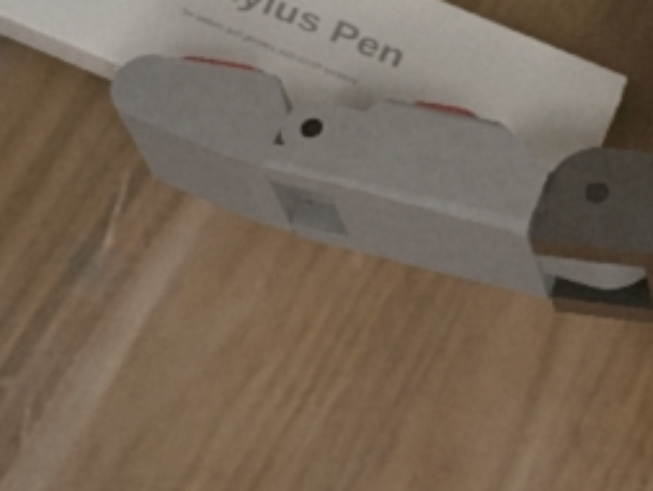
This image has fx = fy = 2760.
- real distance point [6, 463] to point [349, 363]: 10.1cm
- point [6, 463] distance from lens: 78.1cm
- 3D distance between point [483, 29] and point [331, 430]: 12.6cm
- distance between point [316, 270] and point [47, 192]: 8.2cm
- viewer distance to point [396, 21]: 81.0cm
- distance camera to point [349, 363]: 79.2cm
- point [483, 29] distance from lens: 80.9cm
